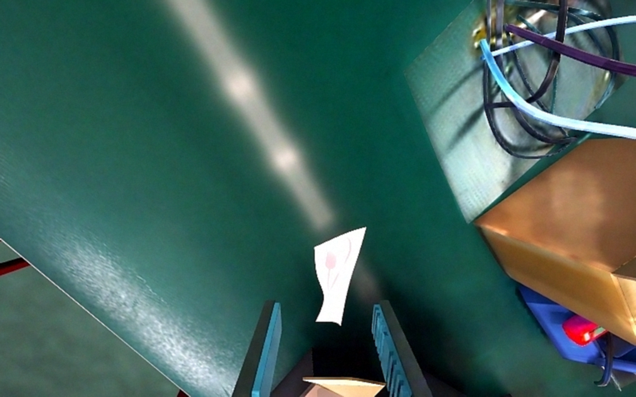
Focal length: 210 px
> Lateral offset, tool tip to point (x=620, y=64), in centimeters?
It comes to 14.5 cm right.
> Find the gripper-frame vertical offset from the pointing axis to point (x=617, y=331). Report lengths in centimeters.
The gripper should go 2.7 cm down.
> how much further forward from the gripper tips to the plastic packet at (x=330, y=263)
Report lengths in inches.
Approximately 2.7 in.
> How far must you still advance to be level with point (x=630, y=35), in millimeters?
104 mm ahead.
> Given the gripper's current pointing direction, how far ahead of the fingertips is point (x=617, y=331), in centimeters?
Close to 1.4 cm.
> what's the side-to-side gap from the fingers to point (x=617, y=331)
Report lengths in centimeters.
Around 20.6 cm right.
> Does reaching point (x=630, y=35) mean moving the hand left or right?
Pretty sure it's right.
